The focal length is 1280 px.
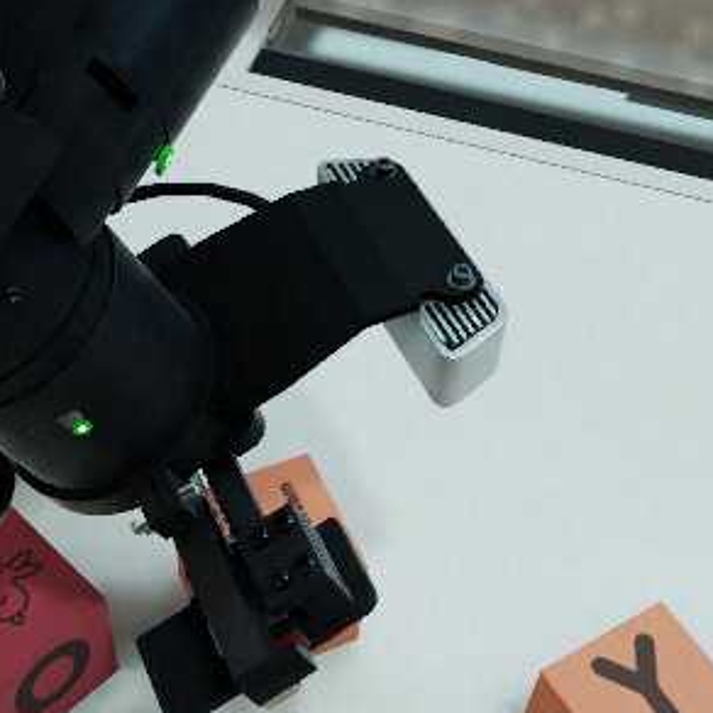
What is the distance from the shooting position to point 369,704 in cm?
43.3

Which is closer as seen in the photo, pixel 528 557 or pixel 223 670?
pixel 223 670

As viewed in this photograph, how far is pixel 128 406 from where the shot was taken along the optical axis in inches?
11.67

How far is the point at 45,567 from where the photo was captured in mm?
402

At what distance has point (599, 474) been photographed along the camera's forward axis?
501 millimetres

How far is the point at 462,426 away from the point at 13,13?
305mm

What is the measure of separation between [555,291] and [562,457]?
0.09 metres

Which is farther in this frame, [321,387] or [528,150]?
[528,150]

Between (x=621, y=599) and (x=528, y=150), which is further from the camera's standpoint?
(x=528, y=150)

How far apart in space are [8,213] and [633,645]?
252mm

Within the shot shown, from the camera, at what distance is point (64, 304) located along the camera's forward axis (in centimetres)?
26.9

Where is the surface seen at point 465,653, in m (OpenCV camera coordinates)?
(0.038, 0.104, 0.448)

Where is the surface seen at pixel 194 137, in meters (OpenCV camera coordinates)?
(-0.078, -0.105, 0.613)

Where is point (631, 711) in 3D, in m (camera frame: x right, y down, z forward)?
(0.083, 0.107, 0.384)

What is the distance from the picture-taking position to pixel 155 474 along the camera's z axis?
1.018 feet

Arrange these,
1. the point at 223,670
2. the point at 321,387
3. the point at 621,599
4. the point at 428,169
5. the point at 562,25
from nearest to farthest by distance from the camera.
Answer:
the point at 223,670 → the point at 621,599 → the point at 321,387 → the point at 428,169 → the point at 562,25

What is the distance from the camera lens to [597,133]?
639 mm

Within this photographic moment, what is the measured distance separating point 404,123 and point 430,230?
0.998 feet

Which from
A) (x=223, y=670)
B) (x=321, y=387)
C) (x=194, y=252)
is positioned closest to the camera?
(x=223, y=670)

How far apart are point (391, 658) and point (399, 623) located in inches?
0.54

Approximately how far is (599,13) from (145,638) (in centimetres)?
46.0

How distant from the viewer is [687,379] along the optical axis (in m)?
0.54

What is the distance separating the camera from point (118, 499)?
314mm
